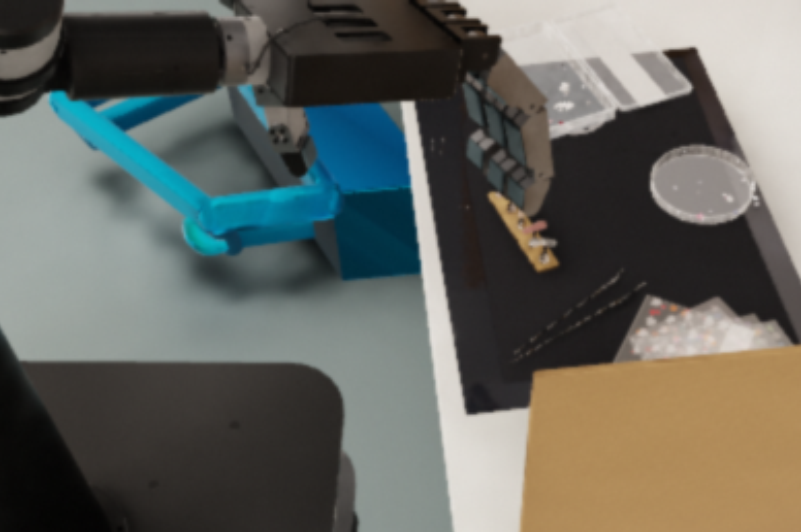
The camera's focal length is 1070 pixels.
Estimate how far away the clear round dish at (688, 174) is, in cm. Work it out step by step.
Actual size ≈ 10.3 cm
Opposite edges: (650, 185), (755, 185)
Size in pixels = 755 - 650 = 105 px
Distance = focal length × actual size / size in pixels = 1070 × 10.3 / 105 = 105.0 cm
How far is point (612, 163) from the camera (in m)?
1.095
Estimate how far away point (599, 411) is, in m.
0.510
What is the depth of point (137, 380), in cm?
139.8
